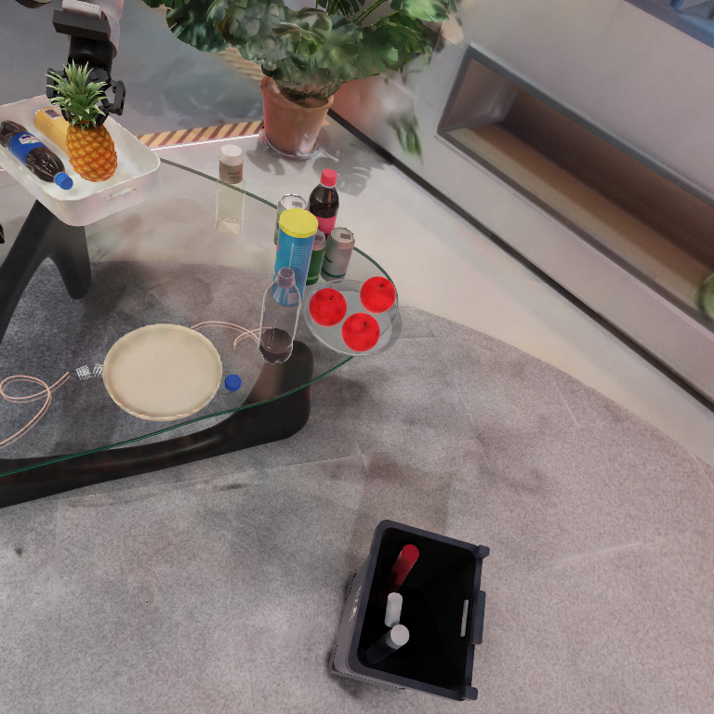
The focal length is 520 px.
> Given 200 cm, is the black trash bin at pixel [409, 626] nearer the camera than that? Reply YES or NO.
YES.
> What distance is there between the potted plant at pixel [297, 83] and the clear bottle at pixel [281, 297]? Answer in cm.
Approx. 105.8 cm.
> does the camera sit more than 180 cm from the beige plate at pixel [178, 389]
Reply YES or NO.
NO.
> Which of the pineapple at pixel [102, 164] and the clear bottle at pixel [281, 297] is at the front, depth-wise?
The clear bottle.
